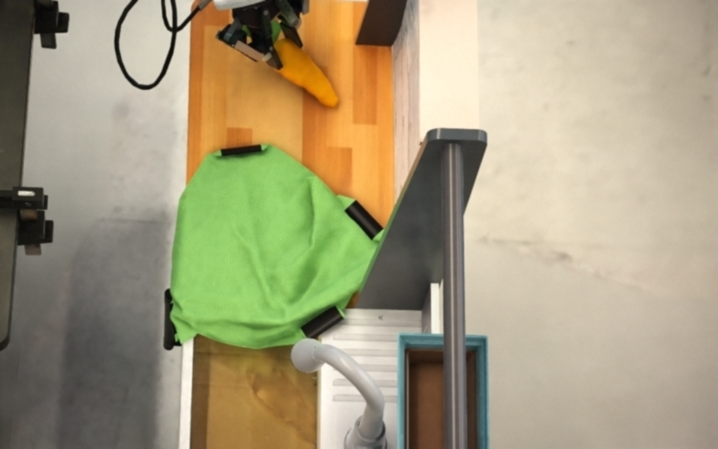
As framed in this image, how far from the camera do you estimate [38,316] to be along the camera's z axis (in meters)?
3.23

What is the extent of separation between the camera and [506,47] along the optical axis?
3.44m

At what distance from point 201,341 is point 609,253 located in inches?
32.64

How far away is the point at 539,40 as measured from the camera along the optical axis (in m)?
3.45

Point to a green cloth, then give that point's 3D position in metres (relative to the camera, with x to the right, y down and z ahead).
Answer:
(242, 269), at (-0.135, 0.052, 2.669)

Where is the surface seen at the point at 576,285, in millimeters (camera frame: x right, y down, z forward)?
(313, 87, 3316)

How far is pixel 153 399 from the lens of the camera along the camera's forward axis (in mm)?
3204

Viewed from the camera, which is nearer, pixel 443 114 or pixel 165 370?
pixel 443 114

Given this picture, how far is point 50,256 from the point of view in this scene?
3.27 m

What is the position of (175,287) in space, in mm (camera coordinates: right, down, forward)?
(-213, 73, 2665)

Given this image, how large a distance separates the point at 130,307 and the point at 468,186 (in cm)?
104.6

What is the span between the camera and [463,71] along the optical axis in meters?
2.27

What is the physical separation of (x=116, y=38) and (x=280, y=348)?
1.386 feet

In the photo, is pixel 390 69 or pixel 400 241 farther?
pixel 390 69

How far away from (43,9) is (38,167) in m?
0.68

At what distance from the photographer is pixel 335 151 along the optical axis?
8.987 ft

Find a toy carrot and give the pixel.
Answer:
[309,75]

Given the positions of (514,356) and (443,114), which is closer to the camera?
(443,114)

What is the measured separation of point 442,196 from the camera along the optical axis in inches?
86.35
